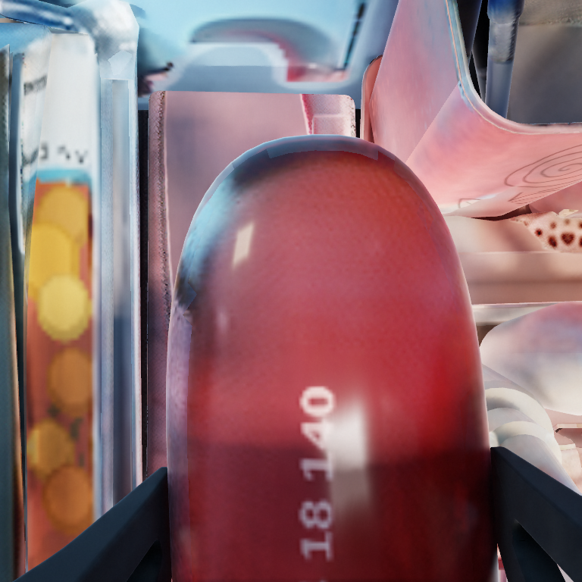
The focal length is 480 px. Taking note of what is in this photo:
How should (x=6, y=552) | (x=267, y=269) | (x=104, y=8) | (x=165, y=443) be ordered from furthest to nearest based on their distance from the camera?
(x=165, y=443), (x=104, y=8), (x=6, y=552), (x=267, y=269)

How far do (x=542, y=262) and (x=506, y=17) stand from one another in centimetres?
12.3

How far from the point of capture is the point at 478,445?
9.5 cm

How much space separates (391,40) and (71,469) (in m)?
0.191

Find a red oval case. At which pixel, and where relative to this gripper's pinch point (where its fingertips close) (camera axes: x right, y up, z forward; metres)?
(322, 373), offset (-0.003, 0.027, -0.020)

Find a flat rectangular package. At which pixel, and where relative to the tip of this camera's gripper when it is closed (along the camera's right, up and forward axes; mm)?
(82, 284), offset (-82, 44, 63)

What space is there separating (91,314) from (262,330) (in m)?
0.104

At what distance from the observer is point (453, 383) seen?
93 mm

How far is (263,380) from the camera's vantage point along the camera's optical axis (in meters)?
0.089

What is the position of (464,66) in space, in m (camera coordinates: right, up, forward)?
(0.043, 0.056, 0.121)

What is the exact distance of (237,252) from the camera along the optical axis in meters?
0.093

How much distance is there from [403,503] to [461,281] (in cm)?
4.4

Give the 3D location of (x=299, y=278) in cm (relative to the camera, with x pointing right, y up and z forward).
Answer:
(0.2, 0.2, 9.0)

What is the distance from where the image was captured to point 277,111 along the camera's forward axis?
0.225 meters

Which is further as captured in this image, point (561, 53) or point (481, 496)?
point (561, 53)

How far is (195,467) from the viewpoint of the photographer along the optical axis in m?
0.093

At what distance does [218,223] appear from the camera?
3.76 inches

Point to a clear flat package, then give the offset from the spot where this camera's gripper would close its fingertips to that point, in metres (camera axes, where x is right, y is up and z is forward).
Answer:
(131, 343), offset (-0.068, 0.023, 0.072)

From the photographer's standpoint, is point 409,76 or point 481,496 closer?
point 481,496

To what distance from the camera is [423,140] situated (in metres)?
0.160
